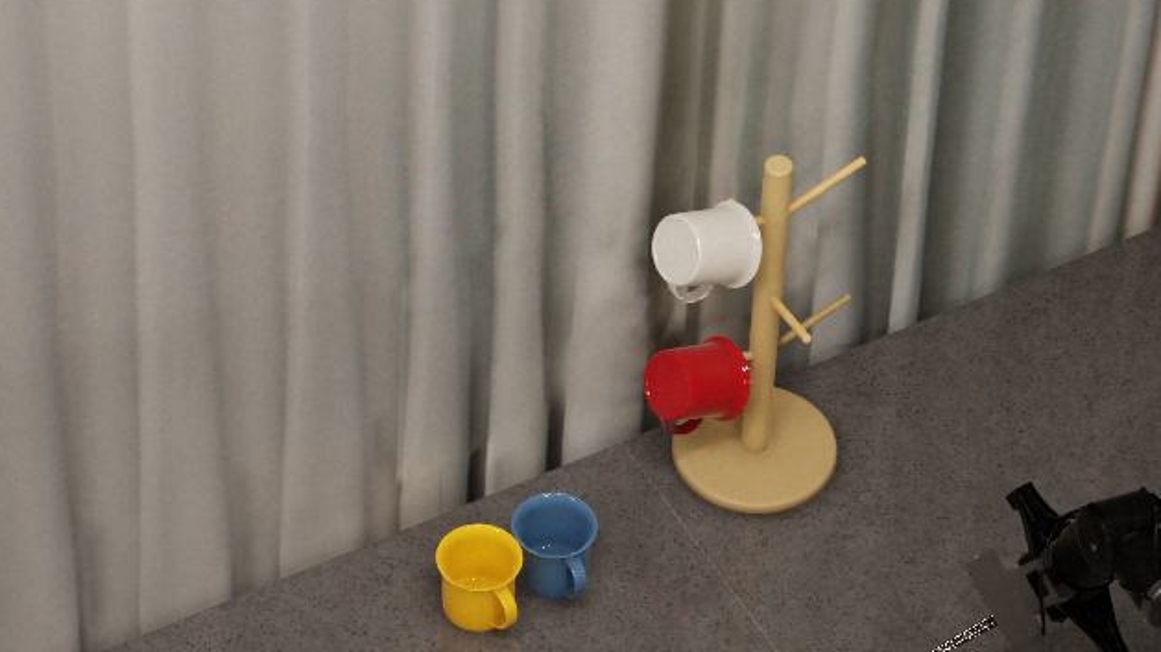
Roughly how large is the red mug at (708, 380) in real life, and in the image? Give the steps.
Real span ≈ 9.4 cm
Opposite edges: (648, 400), (749, 368)
Apparent span = √((749 − 648)² + (400 − 368)²) = 106 px
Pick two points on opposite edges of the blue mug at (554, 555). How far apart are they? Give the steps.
Real span ≈ 9.5 cm
Opposite edges: (554, 491), (554, 598)
Apparent span = 598 − 491 = 107 px
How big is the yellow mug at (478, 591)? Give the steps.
Real span ≈ 9.4 cm
Opposite edges: (478, 525), (478, 631)
Apparent span = 631 − 525 = 106 px
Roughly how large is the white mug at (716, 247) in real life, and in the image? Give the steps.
Real span ≈ 9.5 cm
Opposite edges: (655, 267), (760, 233)
Apparent span = √((760 − 655)² + (267 − 233)²) = 110 px
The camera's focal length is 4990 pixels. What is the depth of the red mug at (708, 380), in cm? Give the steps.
Distance = focal length × real span ÷ apparent span = 4990 × 9.4 ÷ 106 = 442.5 cm
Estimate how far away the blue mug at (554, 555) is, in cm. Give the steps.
Distance = focal length × real span ÷ apparent span = 4990 × 9.5 ÷ 107 = 443.0 cm
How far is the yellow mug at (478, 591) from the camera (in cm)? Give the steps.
Distance = focal length × real span ÷ apparent span = 4990 × 9.4 ÷ 106 = 442.5 cm
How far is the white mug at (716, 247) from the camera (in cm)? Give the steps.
Distance = focal length × real span ÷ apparent span = 4990 × 9.5 ÷ 110 = 431.0 cm
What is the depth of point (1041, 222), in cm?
471.9
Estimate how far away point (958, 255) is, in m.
4.688
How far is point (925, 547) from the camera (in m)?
4.488
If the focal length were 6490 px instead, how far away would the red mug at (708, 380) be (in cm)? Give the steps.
Distance = focal length × real span ÷ apparent span = 6490 × 9.4 ÷ 106 = 575.5 cm
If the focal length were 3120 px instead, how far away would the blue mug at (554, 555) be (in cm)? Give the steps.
Distance = focal length × real span ÷ apparent span = 3120 × 9.5 ÷ 107 = 277.0 cm
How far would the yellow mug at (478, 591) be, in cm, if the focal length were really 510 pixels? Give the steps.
Distance = focal length × real span ÷ apparent span = 510 × 9.4 ÷ 106 = 45.2 cm
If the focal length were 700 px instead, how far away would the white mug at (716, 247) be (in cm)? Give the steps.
Distance = focal length × real span ÷ apparent span = 700 × 9.5 ÷ 110 = 60.5 cm
